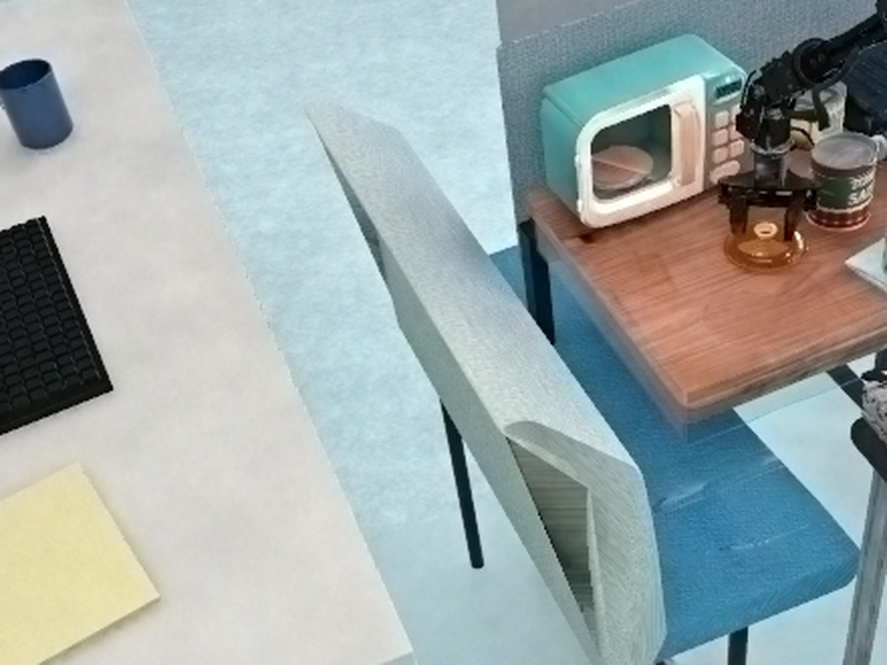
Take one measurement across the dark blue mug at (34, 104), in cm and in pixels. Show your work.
Physical size ≈ 12.1 cm
Opposite edges: (14, 63), (54, 144)
Size in pixels = √((54 − 14)² + (144 − 63)²) = 90 px
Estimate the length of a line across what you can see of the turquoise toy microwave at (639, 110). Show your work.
Physical size ≈ 17.3 cm
Opposite edges: (620, 58), (674, 203)
Size in pixels = √((674 − 620)² + (203 − 58)²) = 155 px
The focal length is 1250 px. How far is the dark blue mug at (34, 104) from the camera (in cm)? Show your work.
Depth = focal length × physical size ÷ size in pixels = 1250 × 12.1 ÷ 90 = 168.1 cm
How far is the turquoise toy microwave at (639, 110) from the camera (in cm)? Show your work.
Depth = focal length × physical size ÷ size in pixels = 1250 × 17.3 ÷ 155 = 139.5 cm
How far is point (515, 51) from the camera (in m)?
1.376
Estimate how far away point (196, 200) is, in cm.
154.8
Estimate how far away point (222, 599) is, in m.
1.093
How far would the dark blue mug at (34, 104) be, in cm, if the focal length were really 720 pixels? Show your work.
Depth = focal length × physical size ÷ size in pixels = 720 × 12.1 ÷ 90 = 96.8 cm
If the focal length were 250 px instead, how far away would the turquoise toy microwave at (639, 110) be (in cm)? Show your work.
Depth = focal length × physical size ÷ size in pixels = 250 × 17.3 ÷ 155 = 27.9 cm
